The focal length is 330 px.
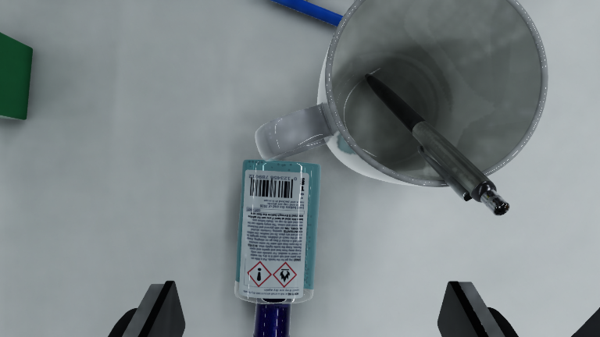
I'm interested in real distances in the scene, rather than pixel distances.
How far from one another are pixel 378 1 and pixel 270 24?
0.337 feet

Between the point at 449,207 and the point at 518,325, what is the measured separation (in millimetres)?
98

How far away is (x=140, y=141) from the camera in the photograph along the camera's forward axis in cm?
22.2

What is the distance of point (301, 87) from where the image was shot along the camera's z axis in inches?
8.97

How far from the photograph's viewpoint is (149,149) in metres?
0.22

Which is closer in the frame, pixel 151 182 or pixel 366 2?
pixel 366 2

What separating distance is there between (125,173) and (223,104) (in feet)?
0.27

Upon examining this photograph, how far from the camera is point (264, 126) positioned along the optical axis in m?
0.15

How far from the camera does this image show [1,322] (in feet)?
0.71

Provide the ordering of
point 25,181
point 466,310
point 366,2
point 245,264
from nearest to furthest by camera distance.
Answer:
1. point 466,310
2. point 366,2
3. point 245,264
4. point 25,181

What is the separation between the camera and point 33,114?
219 mm

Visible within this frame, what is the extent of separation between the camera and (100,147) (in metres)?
0.22

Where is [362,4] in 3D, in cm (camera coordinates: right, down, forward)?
(2.5, -6.7, 13.4)

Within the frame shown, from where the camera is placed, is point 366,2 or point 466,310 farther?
point 366,2

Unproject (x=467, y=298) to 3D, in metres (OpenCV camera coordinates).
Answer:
(0.049, 0.038, 0.096)

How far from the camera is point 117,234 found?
22.1 cm

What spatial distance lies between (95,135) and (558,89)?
326mm
